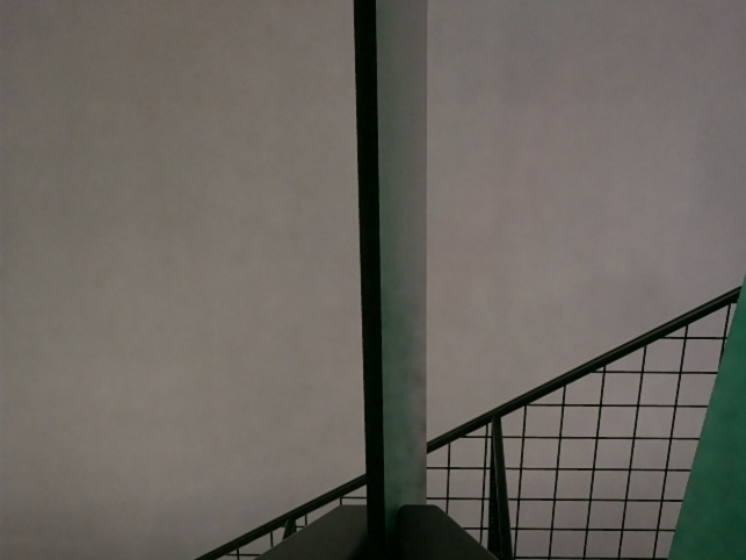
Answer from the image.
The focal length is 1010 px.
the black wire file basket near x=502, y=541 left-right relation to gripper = Right.
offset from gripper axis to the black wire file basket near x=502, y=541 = Right 2.2 cm / down 7.8 cm.
